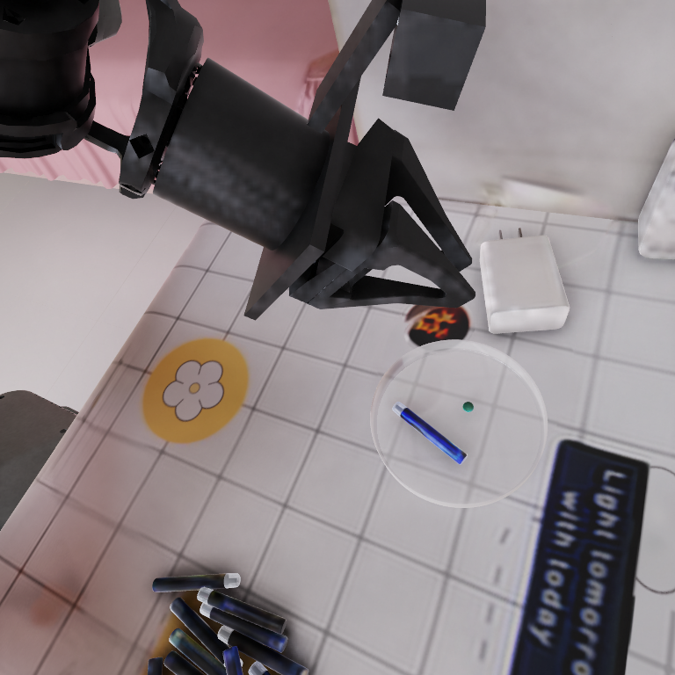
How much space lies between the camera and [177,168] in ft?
0.556

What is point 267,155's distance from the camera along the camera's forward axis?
173mm

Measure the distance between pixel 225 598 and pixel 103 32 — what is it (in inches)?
10.71

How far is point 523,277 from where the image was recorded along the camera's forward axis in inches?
11.22

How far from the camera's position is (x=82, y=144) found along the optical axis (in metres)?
1.302

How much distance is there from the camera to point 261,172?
0.572ft

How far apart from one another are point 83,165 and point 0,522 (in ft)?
3.528

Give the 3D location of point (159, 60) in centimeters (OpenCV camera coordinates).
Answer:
(-5.7, -8.8, 14.8)

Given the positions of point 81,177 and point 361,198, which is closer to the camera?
point 361,198

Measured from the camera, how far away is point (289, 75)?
3.072 feet

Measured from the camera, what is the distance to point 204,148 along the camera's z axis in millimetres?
167

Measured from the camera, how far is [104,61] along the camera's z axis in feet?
3.732

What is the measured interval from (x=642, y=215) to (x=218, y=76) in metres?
0.274

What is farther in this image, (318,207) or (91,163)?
(91,163)

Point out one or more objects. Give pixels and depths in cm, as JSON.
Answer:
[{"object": "white charger plug", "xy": [542, 301], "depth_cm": 27.3}, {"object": "dark ink cartridge", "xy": [199, 658], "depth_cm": 23.9}]

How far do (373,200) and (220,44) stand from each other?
107.2cm

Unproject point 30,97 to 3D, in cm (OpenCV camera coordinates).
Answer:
(-10.6, -8.3, 16.0)

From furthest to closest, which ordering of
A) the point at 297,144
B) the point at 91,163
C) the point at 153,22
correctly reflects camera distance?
the point at 91,163 → the point at 297,144 → the point at 153,22
